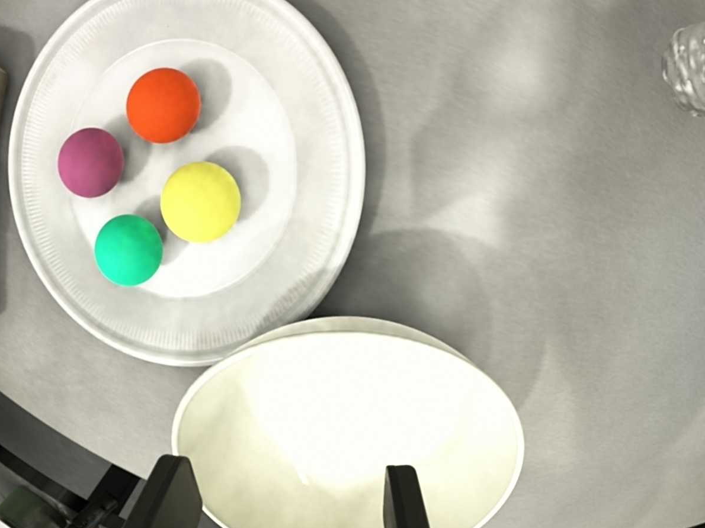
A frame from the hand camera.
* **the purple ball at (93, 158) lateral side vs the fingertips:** left
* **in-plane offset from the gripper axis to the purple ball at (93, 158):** left by 11.2 centimeters; up by 7.7 centimeters
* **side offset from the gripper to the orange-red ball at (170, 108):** left by 6.5 centimeters
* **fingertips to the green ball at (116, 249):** left by 9.9 centimeters; up by 3.1 centimeters; forward by 10.5 centimeters
